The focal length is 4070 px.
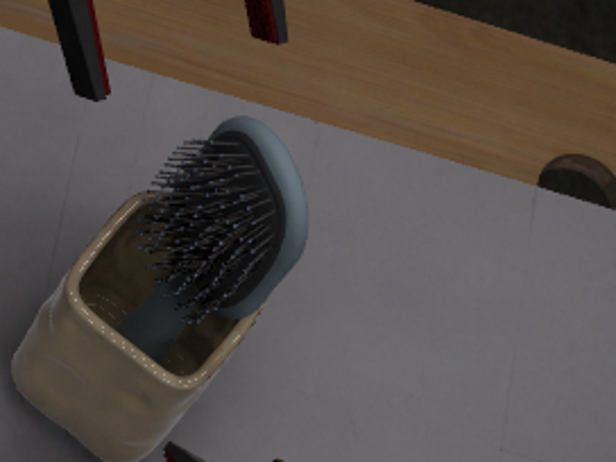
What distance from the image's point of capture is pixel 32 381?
1.904 m

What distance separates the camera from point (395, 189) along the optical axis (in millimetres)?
2050

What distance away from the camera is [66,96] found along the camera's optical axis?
2011 millimetres

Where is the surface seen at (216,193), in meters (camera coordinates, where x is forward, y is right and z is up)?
(1.777, -0.040, 0.016)

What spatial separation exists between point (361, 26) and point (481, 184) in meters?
0.110

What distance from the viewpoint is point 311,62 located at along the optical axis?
2.089 metres

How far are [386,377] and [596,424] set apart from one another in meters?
0.111

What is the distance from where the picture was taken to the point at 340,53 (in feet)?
6.881

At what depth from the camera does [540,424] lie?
2.019 meters

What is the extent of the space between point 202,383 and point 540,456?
23.5 centimetres

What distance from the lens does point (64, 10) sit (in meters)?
1.743

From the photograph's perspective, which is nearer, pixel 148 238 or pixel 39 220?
pixel 148 238

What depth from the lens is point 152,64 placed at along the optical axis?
2.058 meters

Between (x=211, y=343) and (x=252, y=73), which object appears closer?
(x=211, y=343)

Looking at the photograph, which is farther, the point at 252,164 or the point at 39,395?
the point at 39,395

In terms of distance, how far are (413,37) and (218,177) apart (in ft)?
1.129

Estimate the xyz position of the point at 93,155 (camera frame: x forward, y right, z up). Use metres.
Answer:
(2.002, -0.105, 0.037)
